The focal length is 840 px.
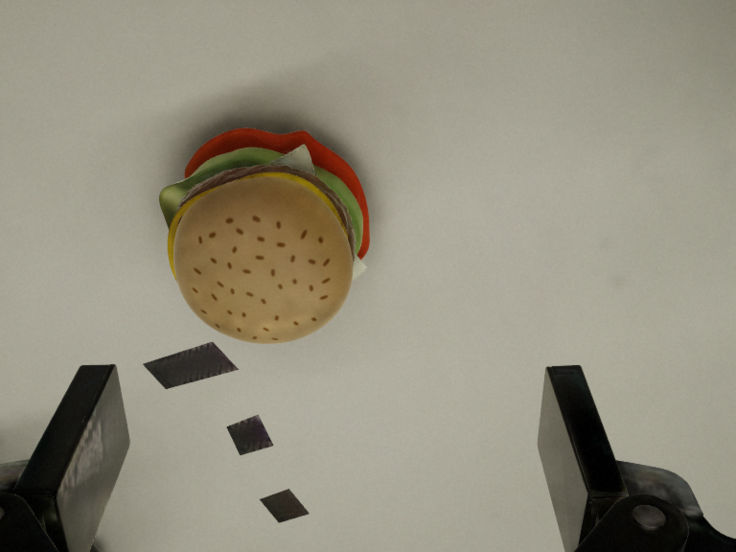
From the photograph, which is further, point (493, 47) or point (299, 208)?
point (493, 47)

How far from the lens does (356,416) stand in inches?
15.81

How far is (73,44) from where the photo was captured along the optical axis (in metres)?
0.311

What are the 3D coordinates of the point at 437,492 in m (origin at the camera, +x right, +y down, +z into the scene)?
(0.035, 0.110, 0.427)

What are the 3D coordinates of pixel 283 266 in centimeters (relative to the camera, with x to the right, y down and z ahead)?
(-2.9, -0.3, 28.5)

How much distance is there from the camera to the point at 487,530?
17.34 inches

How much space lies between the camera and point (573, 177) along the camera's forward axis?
1.104 feet

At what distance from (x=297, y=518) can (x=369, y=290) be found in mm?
146

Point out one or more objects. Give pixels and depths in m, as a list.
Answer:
- toy hamburger (231, 237): 0.283 m

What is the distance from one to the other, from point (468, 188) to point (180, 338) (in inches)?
5.77

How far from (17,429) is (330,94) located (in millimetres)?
231

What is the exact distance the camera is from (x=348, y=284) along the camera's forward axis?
0.304 meters

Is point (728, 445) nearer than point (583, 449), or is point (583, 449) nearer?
point (583, 449)

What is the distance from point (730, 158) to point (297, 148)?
17.1 centimetres

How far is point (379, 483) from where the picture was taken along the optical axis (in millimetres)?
424

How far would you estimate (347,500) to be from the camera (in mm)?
431

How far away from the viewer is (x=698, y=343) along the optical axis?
0.378m
